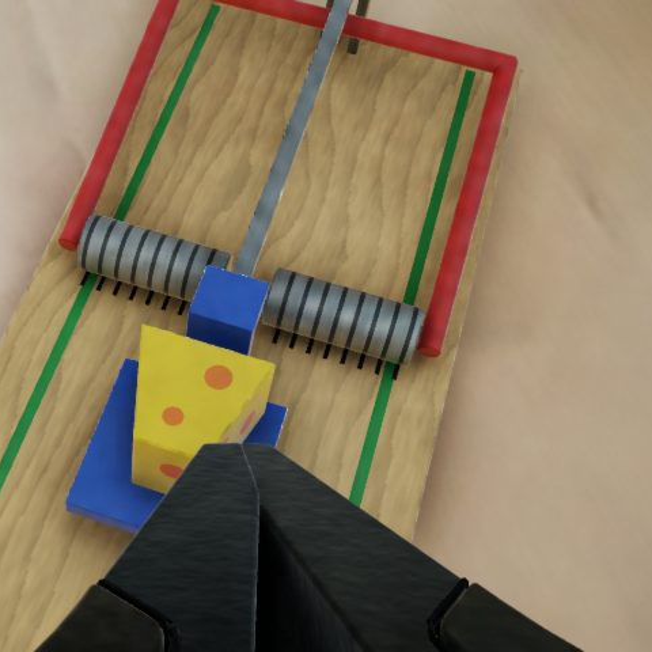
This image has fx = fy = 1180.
Q: Homework: in the wrist camera image, how far above or below the gripper axis is point (459, 156) (mm)?
A: up by 5mm
Q: you're the gripper. is the cheese less than 90mm from your fingertips?
A: yes
Q: What's the fingertip-to-target distance if the target is point (626, 484) (mm)?
A: 118mm
